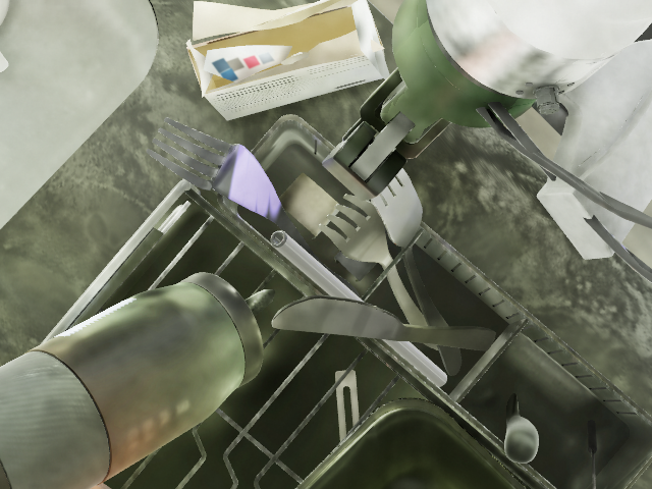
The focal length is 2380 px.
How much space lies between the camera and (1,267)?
4.534 ft

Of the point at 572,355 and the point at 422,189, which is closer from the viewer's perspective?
the point at 572,355

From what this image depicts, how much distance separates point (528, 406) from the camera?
1.326 metres

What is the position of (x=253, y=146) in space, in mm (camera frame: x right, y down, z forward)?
(-42, -57, 1384)

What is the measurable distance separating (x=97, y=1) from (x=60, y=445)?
464 mm

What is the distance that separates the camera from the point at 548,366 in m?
1.327

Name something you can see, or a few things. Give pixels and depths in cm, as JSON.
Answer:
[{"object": "table knife", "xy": [324, 313], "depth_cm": 115.9}, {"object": "light grey tube", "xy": [309, 269], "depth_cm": 116.8}, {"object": "metal utensil", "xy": [351, 378], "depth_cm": 130.9}, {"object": "fork", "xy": [406, 207], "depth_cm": 121.0}]

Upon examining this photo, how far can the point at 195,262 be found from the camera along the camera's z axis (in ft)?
4.491

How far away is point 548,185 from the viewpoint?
101.8 cm

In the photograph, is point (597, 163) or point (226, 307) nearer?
point (597, 163)

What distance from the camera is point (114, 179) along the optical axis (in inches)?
54.47

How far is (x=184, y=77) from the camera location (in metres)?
1.386

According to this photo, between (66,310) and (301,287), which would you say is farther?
(66,310)

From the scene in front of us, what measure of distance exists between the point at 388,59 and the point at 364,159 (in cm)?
31.9

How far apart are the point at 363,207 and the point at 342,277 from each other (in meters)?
0.148

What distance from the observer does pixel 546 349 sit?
1.298 m

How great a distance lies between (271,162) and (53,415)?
0.242 m

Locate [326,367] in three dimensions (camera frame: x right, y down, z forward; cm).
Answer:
(0.0, 7.0, 136.6)
